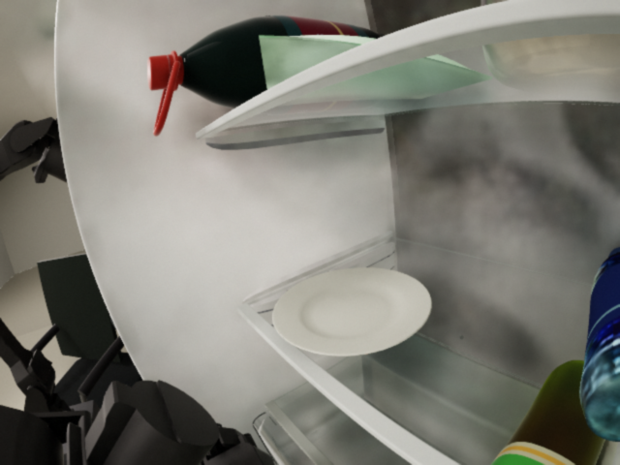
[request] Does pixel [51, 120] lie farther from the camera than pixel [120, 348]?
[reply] No.
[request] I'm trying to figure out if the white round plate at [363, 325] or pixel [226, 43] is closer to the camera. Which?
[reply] Pixel [226, 43].
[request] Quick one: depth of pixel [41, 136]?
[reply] Roughly 0.263 m.
